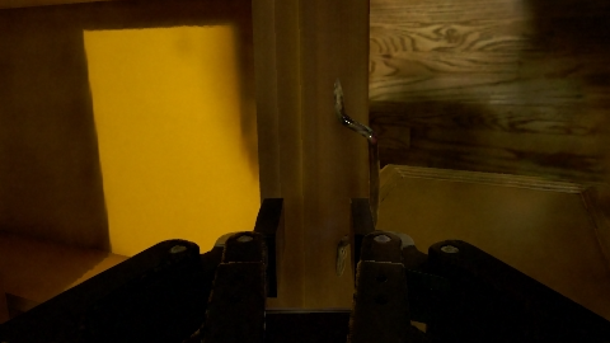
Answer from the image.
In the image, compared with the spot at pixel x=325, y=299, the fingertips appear higher.
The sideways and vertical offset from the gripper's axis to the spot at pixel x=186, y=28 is 106 millimeters to the left and 79 millimeters up.
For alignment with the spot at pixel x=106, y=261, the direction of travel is left.
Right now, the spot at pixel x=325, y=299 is 115 millimeters from the gripper tips.
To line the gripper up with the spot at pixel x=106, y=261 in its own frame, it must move 132 millimeters down.
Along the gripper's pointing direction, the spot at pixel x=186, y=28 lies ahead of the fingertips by 197 millimeters.
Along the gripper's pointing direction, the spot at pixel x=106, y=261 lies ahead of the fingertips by 221 millimeters.
